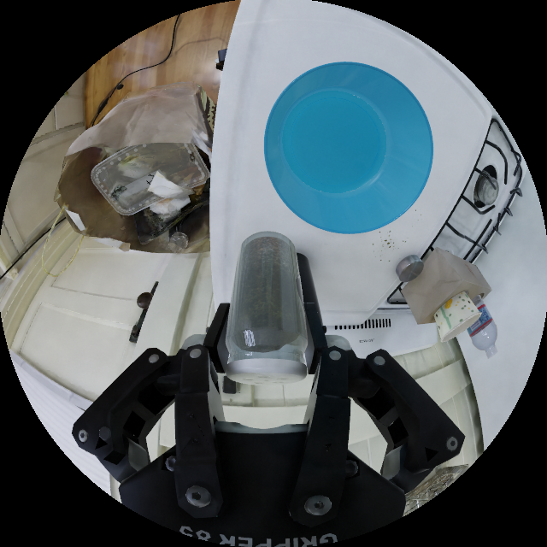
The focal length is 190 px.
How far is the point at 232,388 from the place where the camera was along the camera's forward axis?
29.0 cm

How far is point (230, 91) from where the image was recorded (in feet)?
0.300

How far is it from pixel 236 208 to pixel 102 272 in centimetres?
81.7

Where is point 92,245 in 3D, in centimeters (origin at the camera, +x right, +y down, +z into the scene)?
(-95.4, -14.7, 67.4)

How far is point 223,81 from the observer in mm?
84

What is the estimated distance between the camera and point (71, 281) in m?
0.509

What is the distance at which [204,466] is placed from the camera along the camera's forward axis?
27 millimetres

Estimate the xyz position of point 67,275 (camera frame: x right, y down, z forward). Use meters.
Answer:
(-0.982, 0.010, 0.524)

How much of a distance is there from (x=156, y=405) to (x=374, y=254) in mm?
253

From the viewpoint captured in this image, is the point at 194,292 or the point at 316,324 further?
the point at 194,292

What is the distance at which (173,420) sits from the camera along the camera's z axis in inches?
9.10

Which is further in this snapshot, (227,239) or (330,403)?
(227,239)

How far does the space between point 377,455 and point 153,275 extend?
2.843ft

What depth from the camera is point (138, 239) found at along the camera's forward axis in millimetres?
356

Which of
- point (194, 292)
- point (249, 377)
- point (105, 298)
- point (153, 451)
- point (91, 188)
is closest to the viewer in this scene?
point (249, 377)

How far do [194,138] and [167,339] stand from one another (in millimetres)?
375

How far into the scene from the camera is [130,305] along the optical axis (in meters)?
0.509
